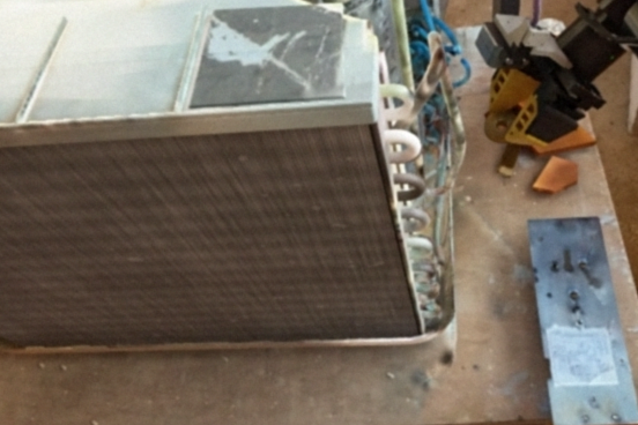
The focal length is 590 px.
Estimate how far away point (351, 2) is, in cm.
45.4
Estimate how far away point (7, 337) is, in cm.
58.6
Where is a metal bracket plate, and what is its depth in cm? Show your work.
Pixel: (564, 261)
Edges: (541, 327), (619, 316)
Size in pixels = sqrt((619 - 541)**2 + (327 - 316)**2) = 79 px
Real size ~ 7.0 cm
Distance = focal length * real size / size in pixels = 590 * 7.0 / 79 = 52.3 cm
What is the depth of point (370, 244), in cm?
40.4
